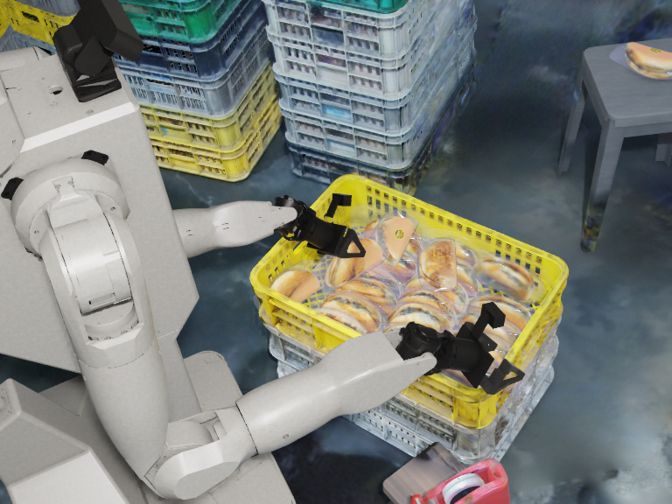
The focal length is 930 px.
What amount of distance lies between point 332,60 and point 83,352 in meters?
1.513

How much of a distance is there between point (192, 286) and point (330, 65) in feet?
3.888

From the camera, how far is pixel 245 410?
4.902 feet

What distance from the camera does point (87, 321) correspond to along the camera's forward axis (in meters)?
1.259

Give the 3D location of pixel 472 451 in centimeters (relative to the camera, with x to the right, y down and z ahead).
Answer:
(30.3, 44.0, 206.8)

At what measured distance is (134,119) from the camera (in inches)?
49.89

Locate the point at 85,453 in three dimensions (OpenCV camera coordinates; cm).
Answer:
(-47.7, 38.3, 177.8)

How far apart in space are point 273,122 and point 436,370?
163.0 cm

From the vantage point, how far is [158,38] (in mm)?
2592

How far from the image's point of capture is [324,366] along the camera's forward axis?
154.4cm

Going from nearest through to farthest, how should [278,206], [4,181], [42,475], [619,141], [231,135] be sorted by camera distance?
[4,181]
[42,475]
[278,206]
[619,141]
[231,135]

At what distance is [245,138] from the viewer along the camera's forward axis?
9.409 ft

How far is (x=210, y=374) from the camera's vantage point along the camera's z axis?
2.156m

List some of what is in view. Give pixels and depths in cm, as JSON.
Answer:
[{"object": "stool", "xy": [638, 109], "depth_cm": 230.4}, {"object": "white crate", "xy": [386, 78], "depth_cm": 249.5}, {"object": "stacked grey crate", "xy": [218, 104], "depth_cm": 272.9}]

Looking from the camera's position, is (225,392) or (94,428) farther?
(225,392)

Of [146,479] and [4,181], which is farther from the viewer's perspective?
[146,479]

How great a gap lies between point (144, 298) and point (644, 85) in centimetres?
159.7

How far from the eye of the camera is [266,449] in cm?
150.4
